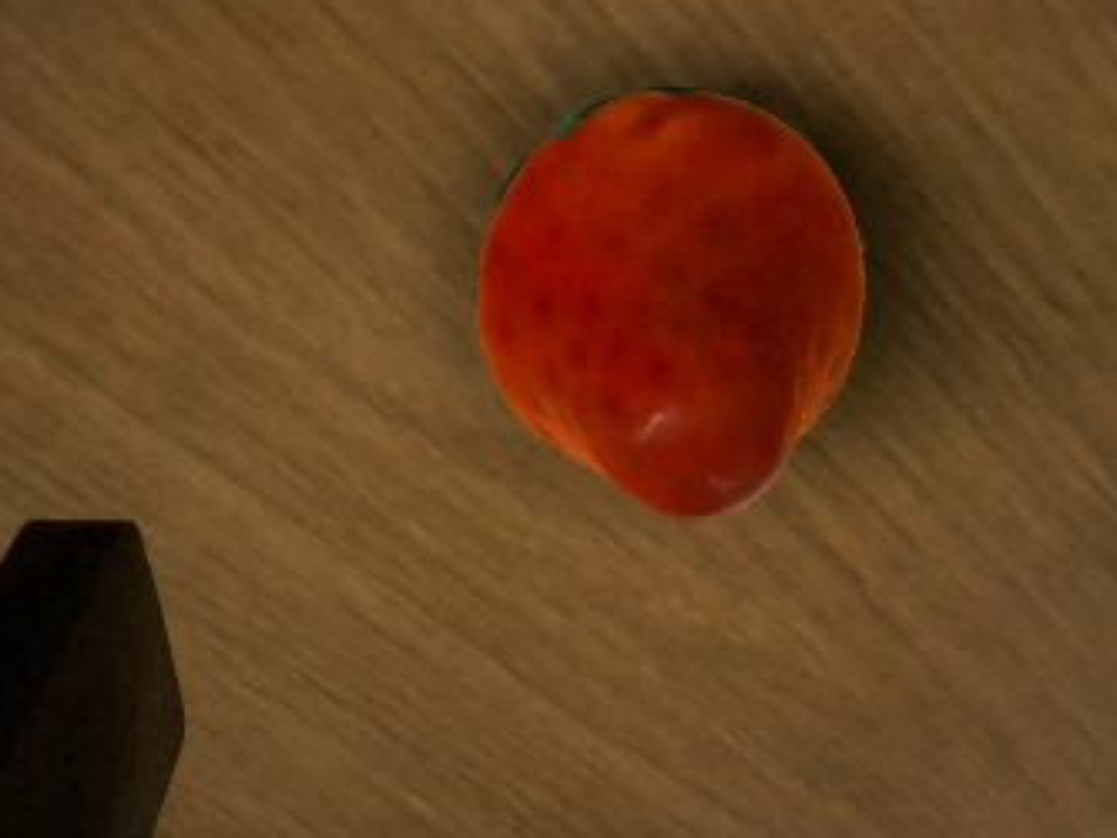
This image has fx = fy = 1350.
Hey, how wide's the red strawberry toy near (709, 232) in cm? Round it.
4
